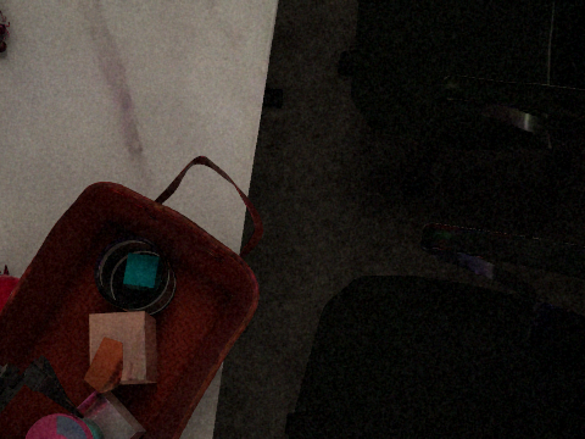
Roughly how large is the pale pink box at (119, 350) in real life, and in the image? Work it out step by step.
Actual size ≈ 8.3 cm
Endpoints: (118, 312), (121, 383)
Size in the image = √((121 − 118)² + (383 − 312)²) = 71 px
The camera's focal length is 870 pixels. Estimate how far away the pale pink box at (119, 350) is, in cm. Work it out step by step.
Distance = focal length × actual size / size in the image = 870 × 8.3 / 71 = 101.7 cm
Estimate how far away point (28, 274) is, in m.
0.979
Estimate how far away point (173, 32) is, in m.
1.220
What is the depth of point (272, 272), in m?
1.868
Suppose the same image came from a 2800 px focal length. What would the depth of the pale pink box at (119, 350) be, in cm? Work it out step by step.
Distance = focal length × actual size / size in the image = 2800 × 8.3 / 71 = 327.3 cm
